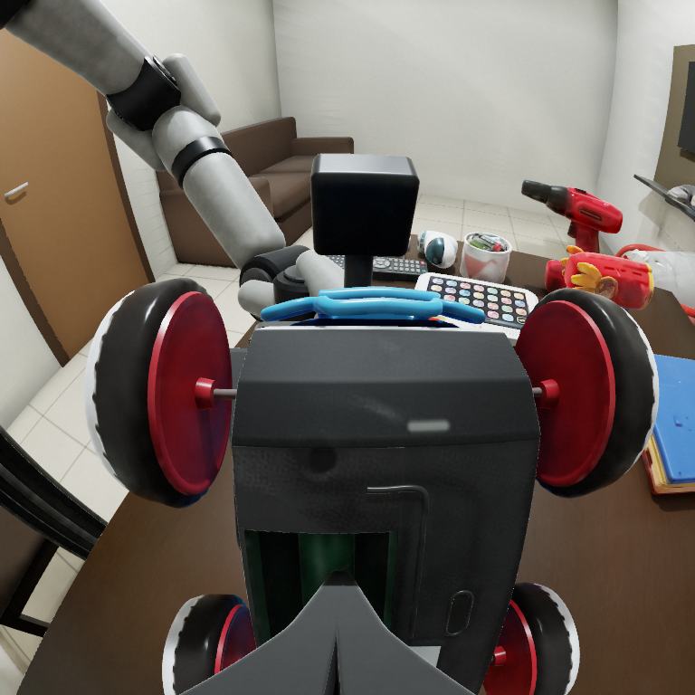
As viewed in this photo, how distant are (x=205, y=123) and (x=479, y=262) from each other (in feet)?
1.425

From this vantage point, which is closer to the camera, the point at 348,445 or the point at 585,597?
the point at 348,445

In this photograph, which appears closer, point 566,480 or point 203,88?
point 566,480

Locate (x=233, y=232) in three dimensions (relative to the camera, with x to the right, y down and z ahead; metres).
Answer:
(-0.099, -0.101, 0.287)

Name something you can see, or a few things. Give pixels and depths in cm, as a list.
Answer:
- white rounded gadget [428,244]: 57.0 cm
- red toy drill [607,218]: 40.4 cm
- black toy car [437,404]: 6.2 cm

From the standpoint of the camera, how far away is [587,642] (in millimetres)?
165

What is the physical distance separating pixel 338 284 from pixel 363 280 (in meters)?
0.052

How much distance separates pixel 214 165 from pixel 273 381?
304 mm

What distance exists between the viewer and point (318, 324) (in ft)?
0.301

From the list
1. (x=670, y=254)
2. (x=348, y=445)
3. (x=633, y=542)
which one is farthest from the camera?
(x=670, y=254)

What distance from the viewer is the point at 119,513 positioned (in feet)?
0.891

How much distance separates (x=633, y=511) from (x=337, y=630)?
373 millimetres

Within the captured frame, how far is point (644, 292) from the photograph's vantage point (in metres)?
0.339

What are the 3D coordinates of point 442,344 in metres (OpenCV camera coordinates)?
(0.020, -0.001, 0.073)

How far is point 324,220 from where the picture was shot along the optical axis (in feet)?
0.442

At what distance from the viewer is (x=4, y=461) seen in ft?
1.060

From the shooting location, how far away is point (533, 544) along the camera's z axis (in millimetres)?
244

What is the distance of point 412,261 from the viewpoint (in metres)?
0.576
